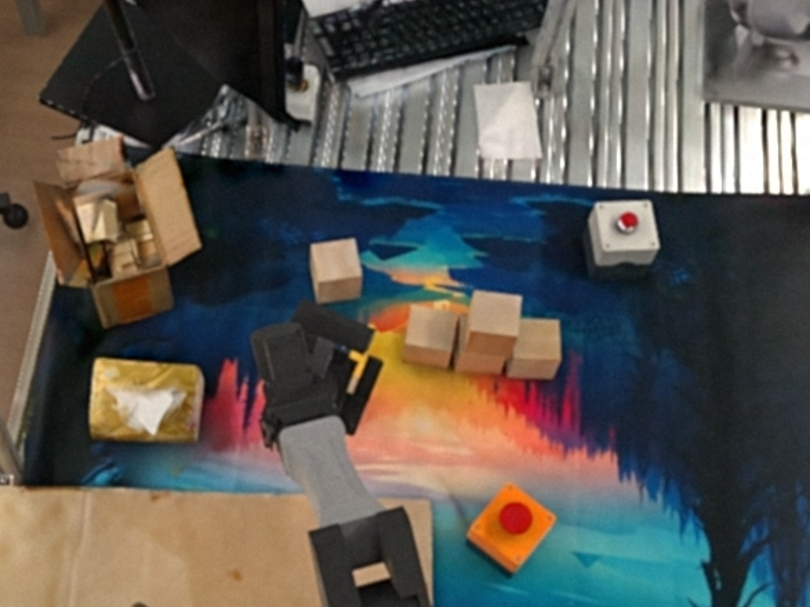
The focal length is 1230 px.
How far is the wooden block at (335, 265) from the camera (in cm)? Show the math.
Actual size ~ 8.1 cm
Edge pixels: (332, 241), (340, 300)
Size in the image = sqrt((340 - 332)**2 + (300 - 241)**2) = 60 px
Distance from the camera = focal length * actual size / size in the image = 1230 * 8.1 / 60 = 166.1 cm
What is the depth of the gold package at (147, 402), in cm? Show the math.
Actual size ~ 13.8 cm
Edge pixels: (91, 398), (201, 406)
Size in the image = sqrt((201 - 91)**2 + (406 - 398)**2) = 110 px
Distance from the camera = focal length * actual size / size in the image = 1230 * 13.8 / 110 = 154.3 cm
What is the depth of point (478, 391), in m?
1.60
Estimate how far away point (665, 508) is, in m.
1.53
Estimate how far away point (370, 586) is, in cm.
110.8
